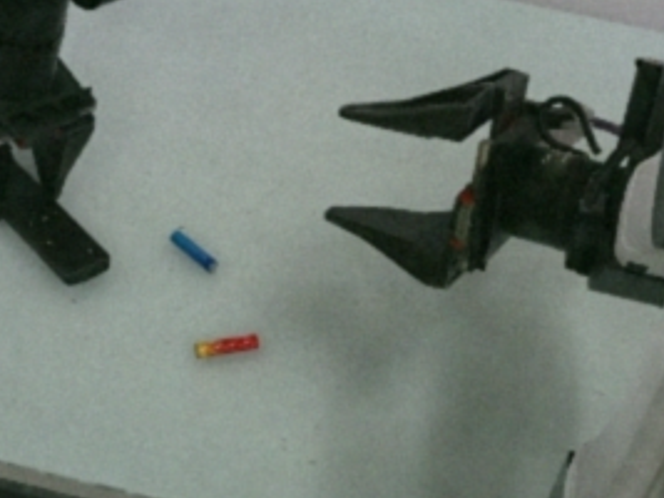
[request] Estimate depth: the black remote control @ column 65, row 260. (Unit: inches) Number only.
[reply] 36.4
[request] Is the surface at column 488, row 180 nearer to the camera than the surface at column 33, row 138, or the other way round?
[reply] surface at column 488, row 180
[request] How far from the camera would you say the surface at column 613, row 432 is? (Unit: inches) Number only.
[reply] 23.4
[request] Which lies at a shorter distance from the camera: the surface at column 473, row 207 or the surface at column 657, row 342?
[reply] surface at column 657, row 342
